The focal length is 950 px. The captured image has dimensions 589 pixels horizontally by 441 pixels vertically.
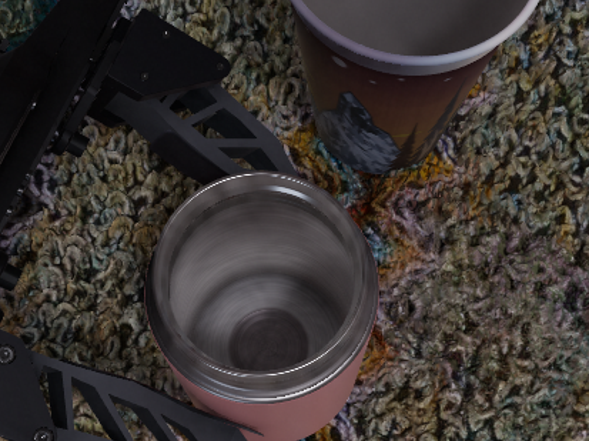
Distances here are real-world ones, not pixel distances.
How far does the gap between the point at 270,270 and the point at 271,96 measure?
9.7 centimetres

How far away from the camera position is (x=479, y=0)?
1.153 feet

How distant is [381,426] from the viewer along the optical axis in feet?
1.20

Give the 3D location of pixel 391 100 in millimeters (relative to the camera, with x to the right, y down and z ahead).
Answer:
(33, -40, 320)

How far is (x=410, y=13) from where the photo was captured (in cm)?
38.9

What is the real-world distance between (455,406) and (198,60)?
6.77 inches

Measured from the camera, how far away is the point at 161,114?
0.29m

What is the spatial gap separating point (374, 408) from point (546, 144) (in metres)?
0.14

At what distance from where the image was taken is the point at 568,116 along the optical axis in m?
0.41

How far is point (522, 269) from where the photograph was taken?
38.6 centimetres

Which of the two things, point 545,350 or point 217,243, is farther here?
point 545,350

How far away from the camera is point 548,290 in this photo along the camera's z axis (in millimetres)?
384

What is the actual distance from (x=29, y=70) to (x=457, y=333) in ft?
0.65

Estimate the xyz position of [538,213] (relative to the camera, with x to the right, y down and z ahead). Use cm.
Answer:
(10.2, -0.3, 39.4)

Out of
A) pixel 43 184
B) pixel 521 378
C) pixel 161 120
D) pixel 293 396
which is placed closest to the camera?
pixel 293 396

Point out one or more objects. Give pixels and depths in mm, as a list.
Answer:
- pink cup [293,266]: 340 mm

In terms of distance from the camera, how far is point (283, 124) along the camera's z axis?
0.41 m

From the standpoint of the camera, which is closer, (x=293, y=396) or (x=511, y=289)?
(x=293, y=396)
